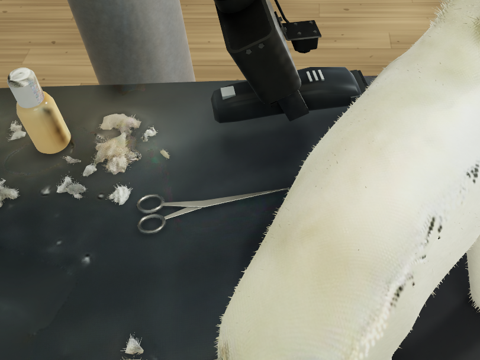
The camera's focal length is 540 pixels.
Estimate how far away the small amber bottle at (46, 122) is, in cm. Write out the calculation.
True size ~ 4.1 cm
Edge pixels: (27, 132), (61, 115)
Apparent size = sqrt((61 - 27)**2 + (132 - 115)**2) = 38 px
Depth = focal length * true size / apparent size = 540 * 4.1 / 38 = 58.3 cm
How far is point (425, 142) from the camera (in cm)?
32.0
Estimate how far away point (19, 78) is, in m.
0.56
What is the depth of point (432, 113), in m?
0.33
